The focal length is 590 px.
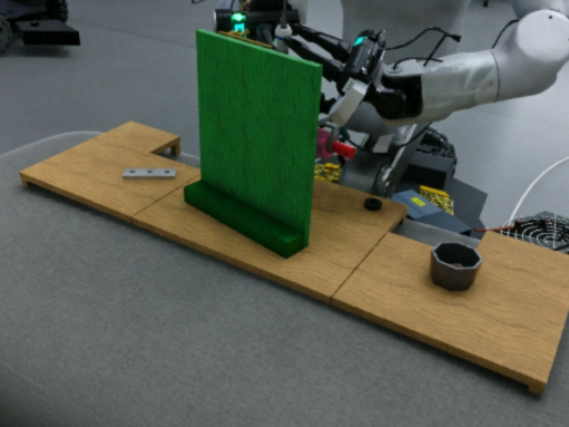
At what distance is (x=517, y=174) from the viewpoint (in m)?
1.790

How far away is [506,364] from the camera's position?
1.948 ft

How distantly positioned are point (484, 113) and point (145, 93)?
4.144ft

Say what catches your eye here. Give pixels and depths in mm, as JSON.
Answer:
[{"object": "green upright panel", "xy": [274, 196], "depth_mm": 749}, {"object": "bin", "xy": [454, 252], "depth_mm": 720}, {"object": "light grey rectangular block", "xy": [133, 173], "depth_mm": 886}, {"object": "board", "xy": [343, 230], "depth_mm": 790}]

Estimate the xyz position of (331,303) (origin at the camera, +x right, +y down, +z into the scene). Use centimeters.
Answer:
(5.3, 10.3, 68.2)

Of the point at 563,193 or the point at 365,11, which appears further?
the point at 563,193

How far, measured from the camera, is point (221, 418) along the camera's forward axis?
1.854ft

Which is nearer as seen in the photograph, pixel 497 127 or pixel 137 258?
pixel 137 258

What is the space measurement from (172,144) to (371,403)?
59.9cm

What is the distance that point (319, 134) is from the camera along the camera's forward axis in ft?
2.362

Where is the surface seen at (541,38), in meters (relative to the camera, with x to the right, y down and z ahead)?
(0.312, -0.212, 0.739)

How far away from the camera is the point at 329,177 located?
142.3 cm

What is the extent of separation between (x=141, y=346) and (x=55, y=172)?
0.386m

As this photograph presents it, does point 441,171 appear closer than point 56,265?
No

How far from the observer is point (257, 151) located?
0.739 meters

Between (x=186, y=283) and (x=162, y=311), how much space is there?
0.051 metres

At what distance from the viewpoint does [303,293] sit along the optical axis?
0.695m

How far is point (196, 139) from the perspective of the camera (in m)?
1.906
